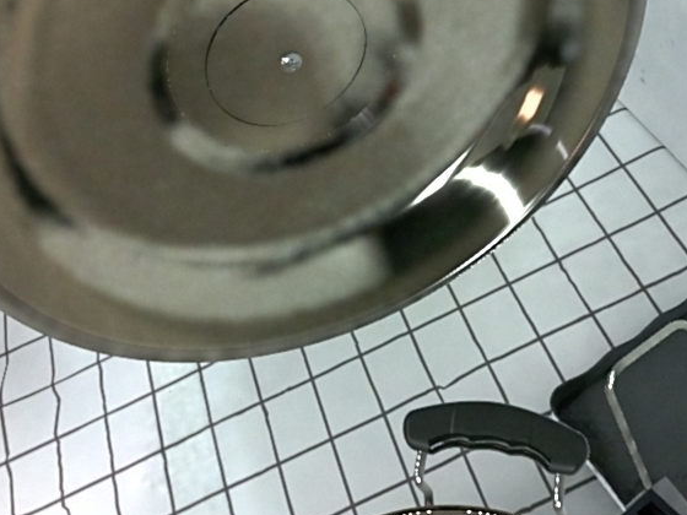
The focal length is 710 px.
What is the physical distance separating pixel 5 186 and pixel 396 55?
5.27 inches

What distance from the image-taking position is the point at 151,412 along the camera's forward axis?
543 mm

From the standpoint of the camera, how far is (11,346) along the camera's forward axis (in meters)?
0.620

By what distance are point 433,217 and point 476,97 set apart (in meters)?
0.056

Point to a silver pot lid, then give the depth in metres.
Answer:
(193, 49), 0.222 metres

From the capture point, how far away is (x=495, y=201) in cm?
29.0

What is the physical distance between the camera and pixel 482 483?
0.439 meters

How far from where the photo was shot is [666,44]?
43.6 cm

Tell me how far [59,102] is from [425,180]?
14.4cm

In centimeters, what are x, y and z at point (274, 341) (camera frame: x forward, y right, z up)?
(28.6, -2.7, -3.3)

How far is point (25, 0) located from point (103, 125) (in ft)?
0.160

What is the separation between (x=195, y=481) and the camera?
50.4 cm

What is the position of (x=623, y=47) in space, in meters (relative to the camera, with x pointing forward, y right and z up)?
(0.227, 0.094, 0.071)

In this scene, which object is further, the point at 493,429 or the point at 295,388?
the point at 295,388

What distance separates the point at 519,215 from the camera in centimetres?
28.3

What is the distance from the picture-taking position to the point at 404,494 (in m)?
0.452

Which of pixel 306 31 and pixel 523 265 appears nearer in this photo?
pixel 306 31
